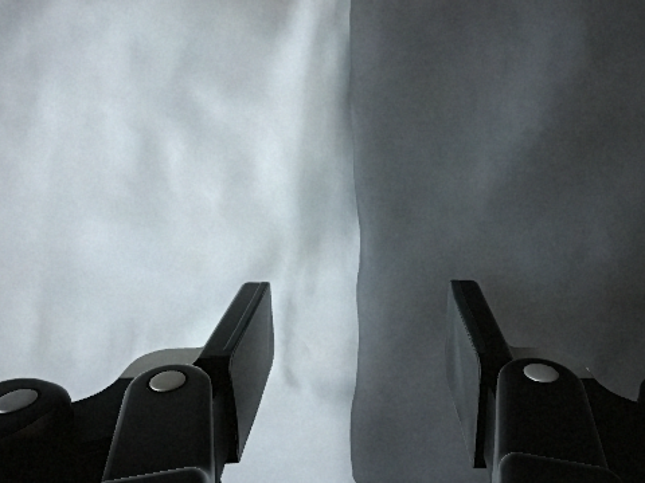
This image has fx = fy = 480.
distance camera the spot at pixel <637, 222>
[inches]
6.3 inches
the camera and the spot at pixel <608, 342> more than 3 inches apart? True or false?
true
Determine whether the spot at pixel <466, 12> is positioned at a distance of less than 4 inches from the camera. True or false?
false
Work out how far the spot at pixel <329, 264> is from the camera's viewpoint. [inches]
7.3 inches
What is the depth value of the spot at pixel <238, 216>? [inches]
7.1 inches
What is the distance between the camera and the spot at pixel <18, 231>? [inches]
7.3 inches
